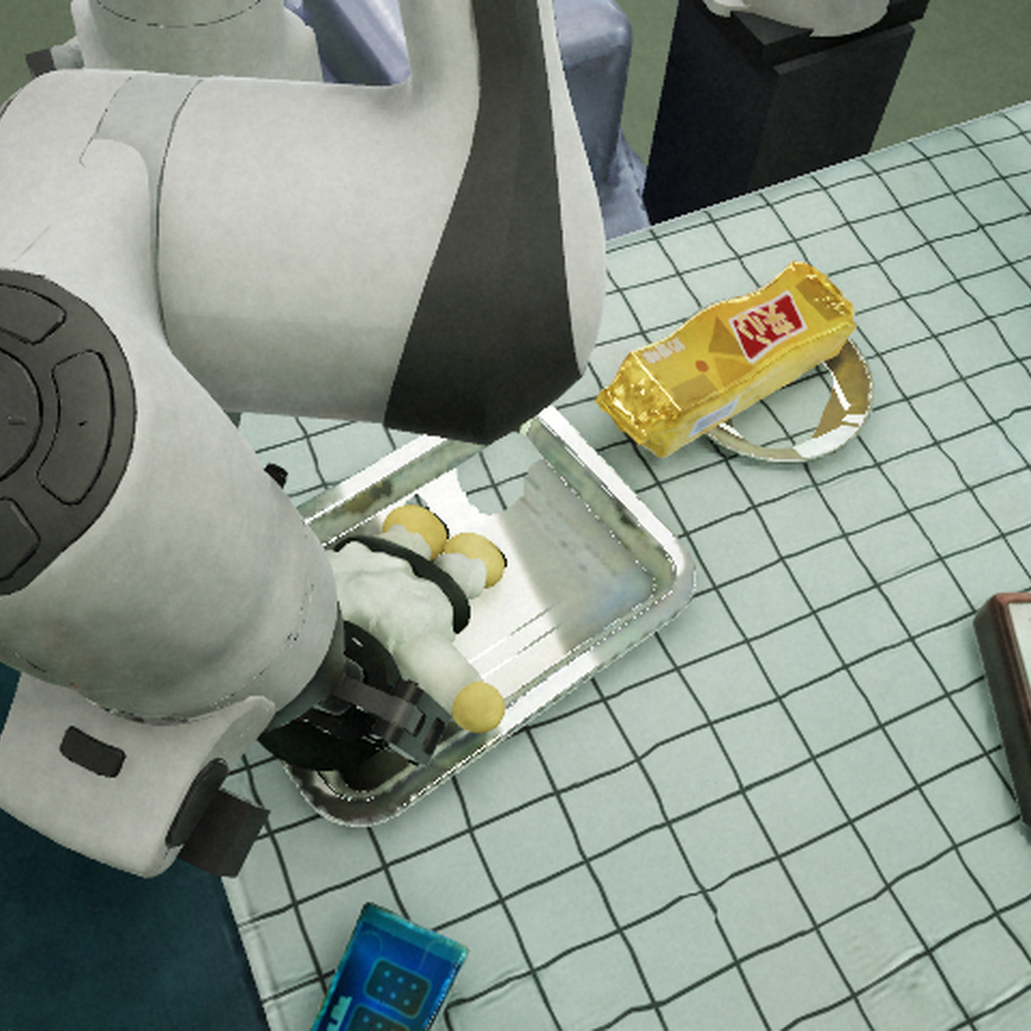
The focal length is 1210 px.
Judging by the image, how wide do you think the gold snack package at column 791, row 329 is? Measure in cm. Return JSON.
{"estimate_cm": 6.7}

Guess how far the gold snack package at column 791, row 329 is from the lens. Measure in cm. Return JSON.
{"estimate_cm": 73.4}

